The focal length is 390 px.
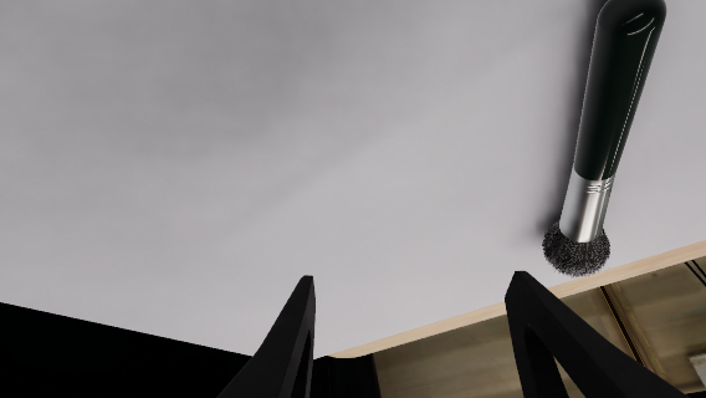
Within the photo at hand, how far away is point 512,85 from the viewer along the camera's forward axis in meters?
0.146

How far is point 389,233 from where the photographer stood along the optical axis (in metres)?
0.224

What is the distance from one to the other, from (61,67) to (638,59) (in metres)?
0.178

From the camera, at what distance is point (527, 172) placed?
0.190 metres

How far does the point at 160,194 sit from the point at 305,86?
8.8cm

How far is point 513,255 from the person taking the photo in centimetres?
26.4

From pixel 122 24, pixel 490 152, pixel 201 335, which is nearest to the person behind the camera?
pixel 122 24

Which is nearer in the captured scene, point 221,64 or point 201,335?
point 221,64

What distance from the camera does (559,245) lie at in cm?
21.6

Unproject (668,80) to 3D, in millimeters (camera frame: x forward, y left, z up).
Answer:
(151, -122, 46)

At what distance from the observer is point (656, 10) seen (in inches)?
4.33

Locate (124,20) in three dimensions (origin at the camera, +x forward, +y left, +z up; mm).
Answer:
(114, 65, 51)

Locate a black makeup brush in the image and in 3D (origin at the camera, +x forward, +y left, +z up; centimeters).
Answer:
[618,87], at (12.8, -8.7, 3.7)

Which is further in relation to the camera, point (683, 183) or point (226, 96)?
point (683, 183)

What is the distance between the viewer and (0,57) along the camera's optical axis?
0.119m

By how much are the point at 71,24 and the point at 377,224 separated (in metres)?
0.152

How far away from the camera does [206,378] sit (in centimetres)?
135.3

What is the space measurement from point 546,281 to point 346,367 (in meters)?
1.267
